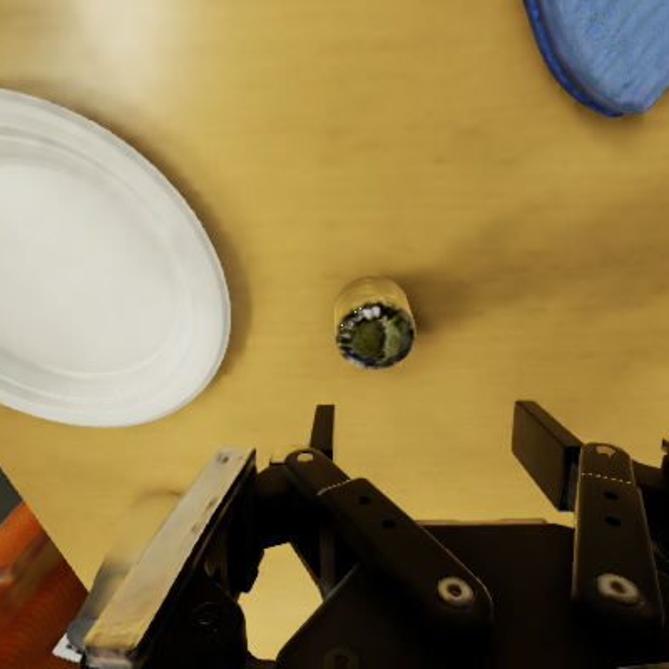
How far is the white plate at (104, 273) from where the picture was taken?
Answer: Approximately 212 mm.
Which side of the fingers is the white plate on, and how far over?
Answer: Left by 151 mm.
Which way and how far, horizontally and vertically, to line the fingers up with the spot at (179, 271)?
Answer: Left by 111 mm; up by 54 mm.
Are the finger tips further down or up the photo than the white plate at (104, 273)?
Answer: Down.
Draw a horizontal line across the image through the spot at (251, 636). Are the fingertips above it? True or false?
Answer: True.
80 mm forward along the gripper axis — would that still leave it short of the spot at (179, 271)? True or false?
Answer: False.
